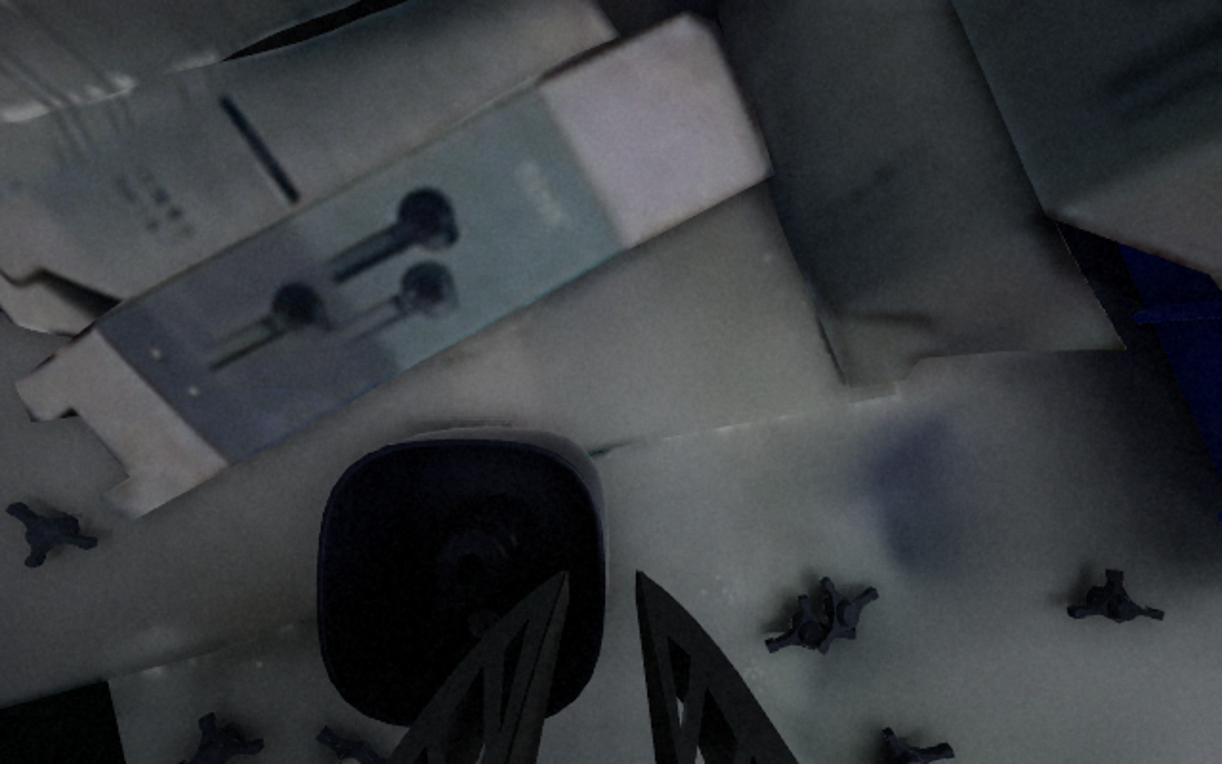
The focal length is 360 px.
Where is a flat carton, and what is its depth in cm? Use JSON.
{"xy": [556, 191], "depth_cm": 14.7}
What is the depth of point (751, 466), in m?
0.164
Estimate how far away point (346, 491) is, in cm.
11.3
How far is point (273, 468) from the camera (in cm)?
16.3
